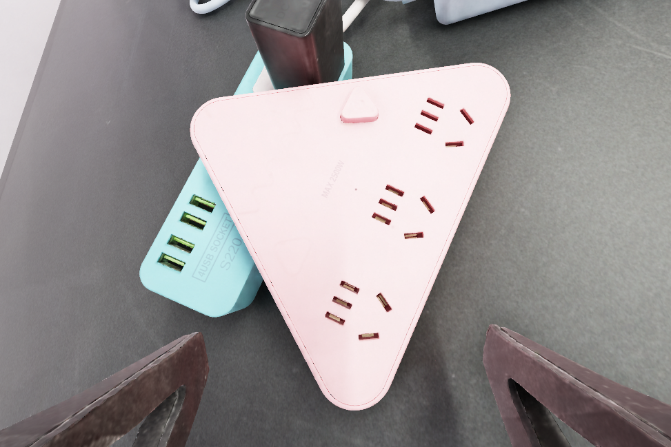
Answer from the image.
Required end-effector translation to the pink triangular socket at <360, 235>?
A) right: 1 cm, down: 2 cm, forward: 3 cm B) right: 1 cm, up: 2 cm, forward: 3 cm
B
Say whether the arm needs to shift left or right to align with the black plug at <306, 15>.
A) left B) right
A
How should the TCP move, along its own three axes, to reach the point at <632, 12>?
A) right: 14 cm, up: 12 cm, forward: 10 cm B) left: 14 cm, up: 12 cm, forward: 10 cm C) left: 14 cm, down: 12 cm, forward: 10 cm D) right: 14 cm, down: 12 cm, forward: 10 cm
A
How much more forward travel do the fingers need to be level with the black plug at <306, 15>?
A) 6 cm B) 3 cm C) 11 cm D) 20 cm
A
